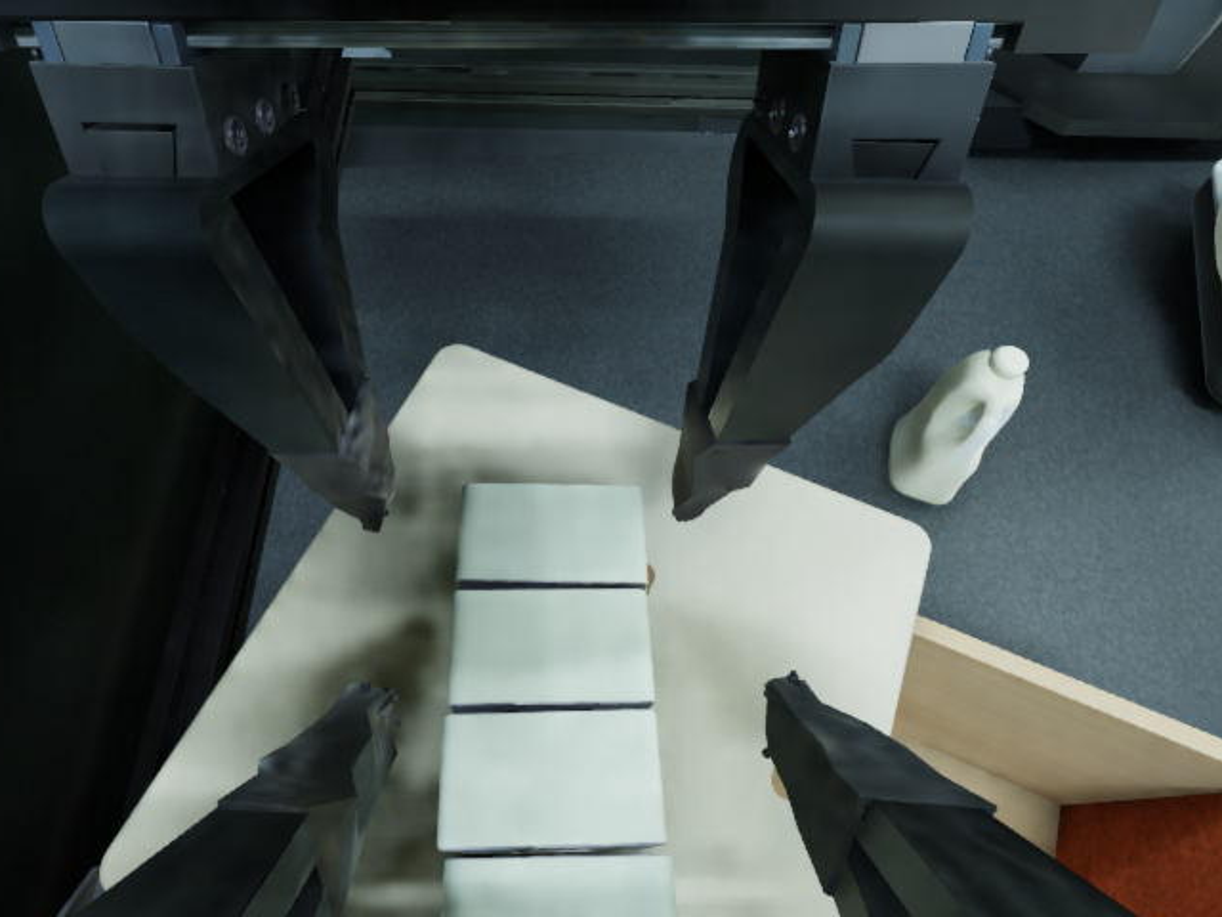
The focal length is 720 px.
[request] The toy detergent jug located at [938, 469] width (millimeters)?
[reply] Looks like 31 mm.
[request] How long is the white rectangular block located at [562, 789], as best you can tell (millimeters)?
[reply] Somewhere around 37 mm.
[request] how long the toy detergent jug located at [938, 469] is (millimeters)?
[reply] It comes to about 70 mm.
